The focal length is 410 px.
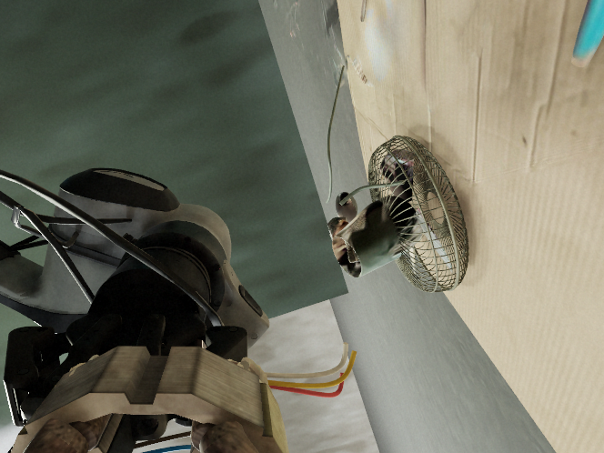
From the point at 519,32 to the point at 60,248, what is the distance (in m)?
0.36

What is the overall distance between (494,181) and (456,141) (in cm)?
7.6

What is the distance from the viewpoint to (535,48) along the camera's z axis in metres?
0.33

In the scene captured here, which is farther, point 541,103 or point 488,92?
point 488,92

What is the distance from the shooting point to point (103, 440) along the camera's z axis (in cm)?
11.9

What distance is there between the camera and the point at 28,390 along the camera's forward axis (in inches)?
6.44

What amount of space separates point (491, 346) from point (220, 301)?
16.41 inches

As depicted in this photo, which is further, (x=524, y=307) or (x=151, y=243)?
(x=524, y=307)

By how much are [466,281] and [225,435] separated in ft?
1.75

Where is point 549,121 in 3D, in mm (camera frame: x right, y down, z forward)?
(177, -72, 339)

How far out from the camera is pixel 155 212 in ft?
1.19

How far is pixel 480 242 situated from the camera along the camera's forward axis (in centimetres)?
51.0

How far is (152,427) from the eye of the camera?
163 mm

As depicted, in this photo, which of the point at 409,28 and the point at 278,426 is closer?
the point at 278,426

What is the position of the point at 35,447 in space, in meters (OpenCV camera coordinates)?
(-0.079, 0.066, 0.103)

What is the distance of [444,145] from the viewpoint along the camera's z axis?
0.53 m

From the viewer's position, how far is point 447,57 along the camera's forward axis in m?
0.46
